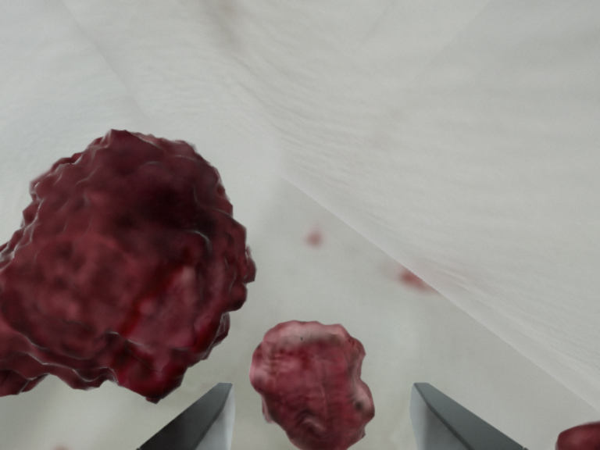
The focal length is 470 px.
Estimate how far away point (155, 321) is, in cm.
10.7
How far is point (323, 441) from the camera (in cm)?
12.6
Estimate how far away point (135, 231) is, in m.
0.104
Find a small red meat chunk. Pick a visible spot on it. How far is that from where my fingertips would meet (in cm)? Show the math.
Where the fingertips would meet: at (322, 392), depth ≈ 12.6 cm
Small red meat chunk: at (290, 381), depth ≈ 12.1 cm
Ahead = object depth - fingertip depth = 12.1 - 12.6 = -0.5 cm
Right of the fingertips ≈ -0.8 cm
Down from the fingertips ≈ -0.5 cm
Distance = sqrt(ahead^2 + right^2 + down^2) = sqrt((-0.5)^2 + (-0.8)^2 + (-0.5)^2) = 1.1 cm
